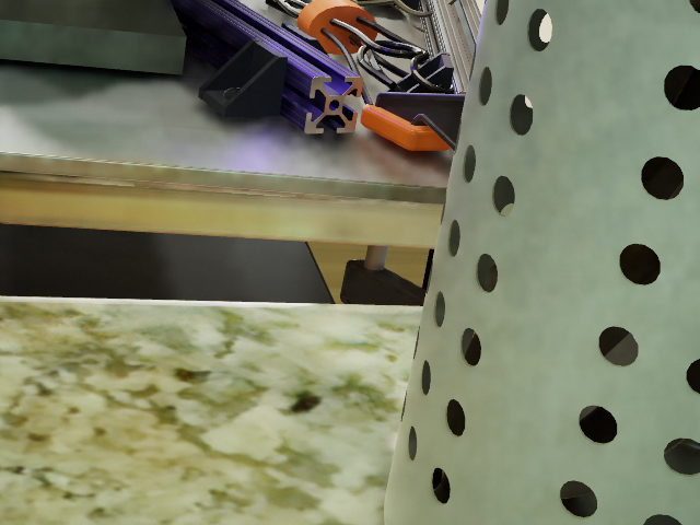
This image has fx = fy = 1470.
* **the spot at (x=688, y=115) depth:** 23 centimeters
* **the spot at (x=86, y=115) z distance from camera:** 59 centimeters
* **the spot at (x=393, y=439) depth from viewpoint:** 36 centimeters
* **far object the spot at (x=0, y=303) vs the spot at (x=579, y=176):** The spot at (x=0, y=303)
